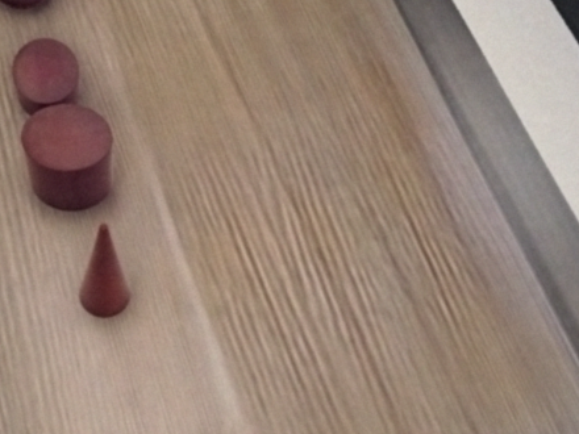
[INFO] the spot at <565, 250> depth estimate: 407 millimeters
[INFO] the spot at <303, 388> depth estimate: 349 millimeters
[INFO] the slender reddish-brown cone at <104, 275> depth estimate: 311 millimeters
